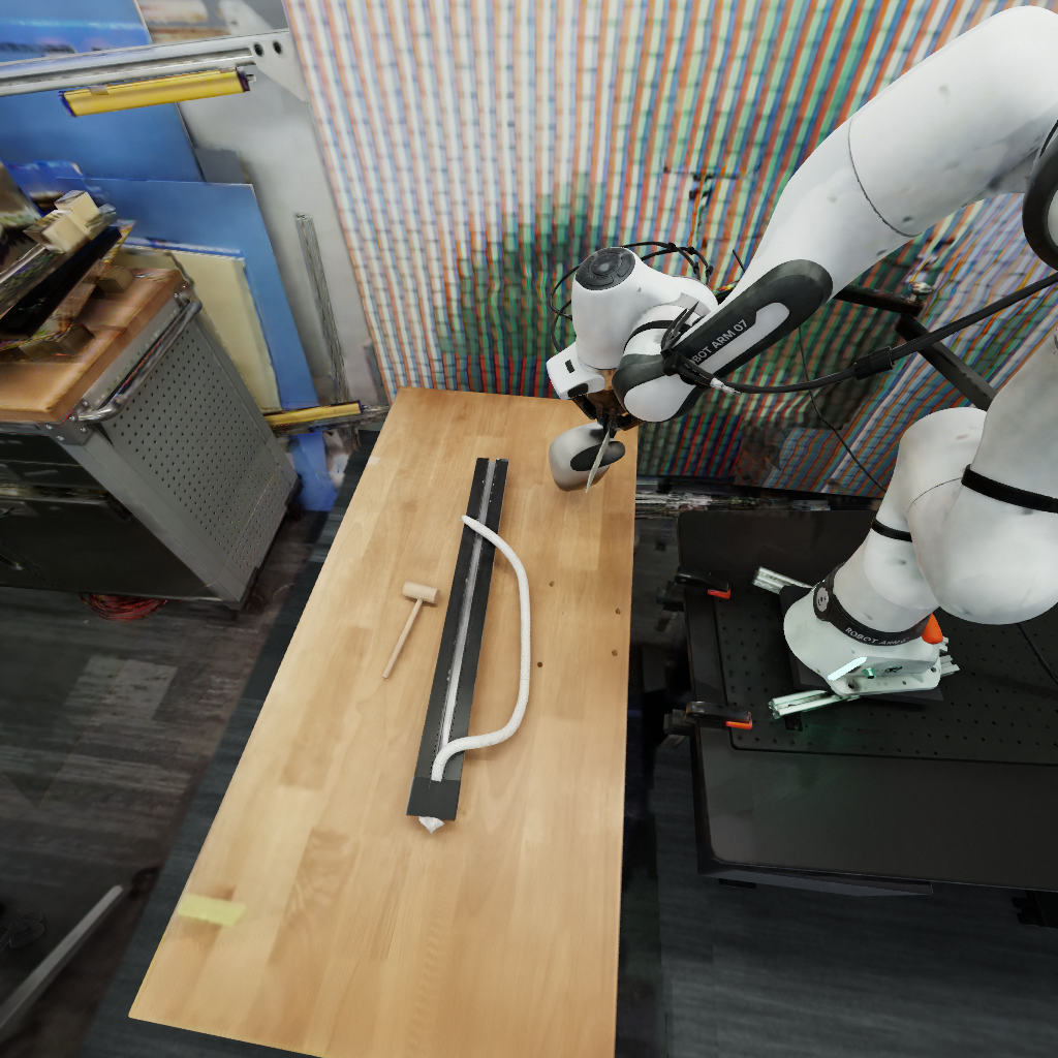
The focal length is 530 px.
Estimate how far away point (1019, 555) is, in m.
0.470
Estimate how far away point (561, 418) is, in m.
1.265
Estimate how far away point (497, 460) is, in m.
1.112
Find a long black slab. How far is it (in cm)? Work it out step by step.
Location: (460, 677)
Edge pixels: (427, 829), (485, 538)
Span in the image = sqrt((485 - 427)^2 + (829 - 538)^2) = 297 px
Actual span ≈ 47.6 cm
Distance = focal length * actual span / span in the image = 530 * 47.6 / 297 = 84.9 cm
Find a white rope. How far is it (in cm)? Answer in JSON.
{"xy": [472, 743], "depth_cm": 77.3}
